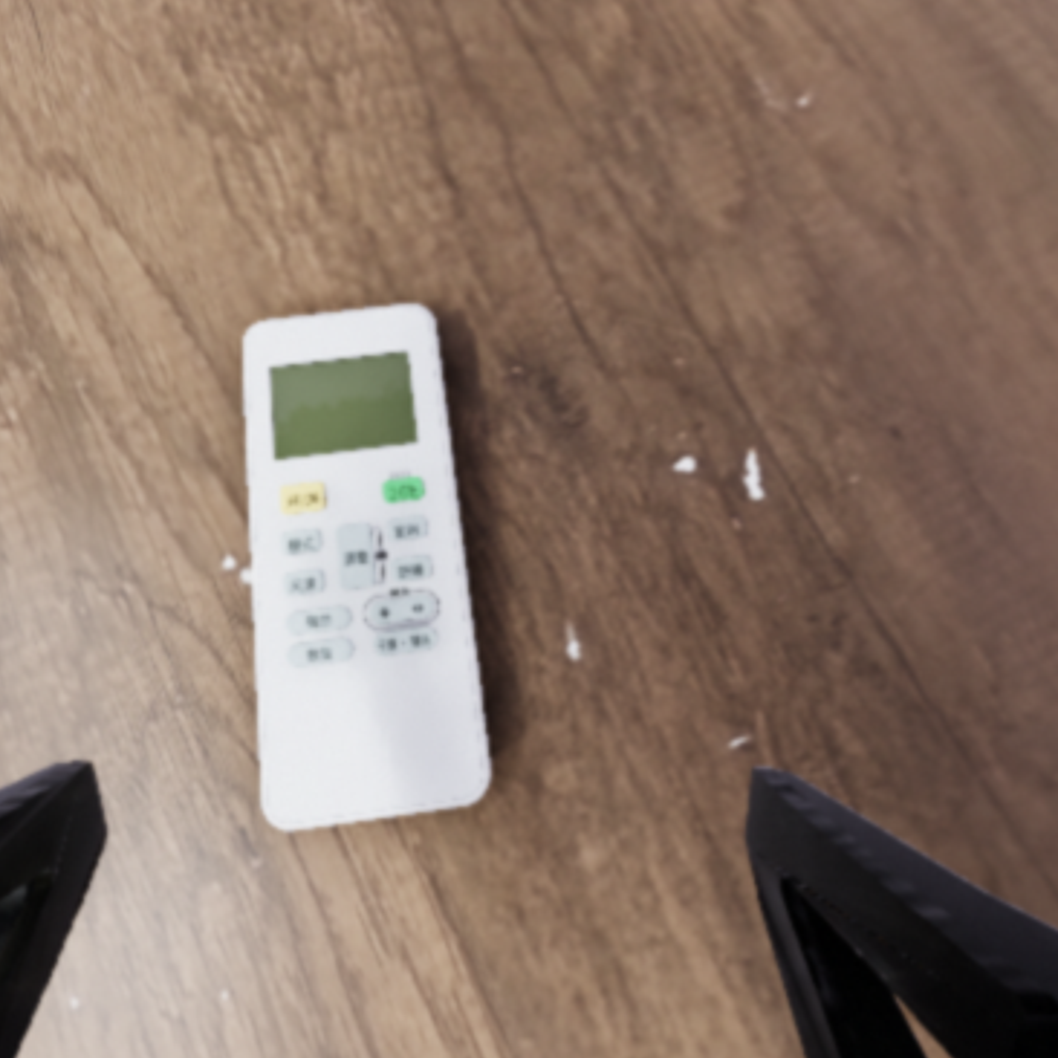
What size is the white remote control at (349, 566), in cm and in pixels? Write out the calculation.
Actual size ≈ 12.8 cm
Edge pixels: (320, 315), (379, 817)
Apparent size = sqrt((379 - 320)^2 + (817 - 315)^2) = 505 px
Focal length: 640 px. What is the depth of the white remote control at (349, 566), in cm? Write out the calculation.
Depth = focal length * actual size / apparent size = 640 * 12.8 / 505 = 16.2 cm
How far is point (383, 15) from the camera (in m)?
0.226
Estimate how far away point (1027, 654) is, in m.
0.175
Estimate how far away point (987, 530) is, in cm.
18.4
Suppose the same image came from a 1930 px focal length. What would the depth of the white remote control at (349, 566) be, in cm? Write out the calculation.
Depth = focal length * actual size / apparent size = 1930 * 12.8 / 505 = 48.9 cm
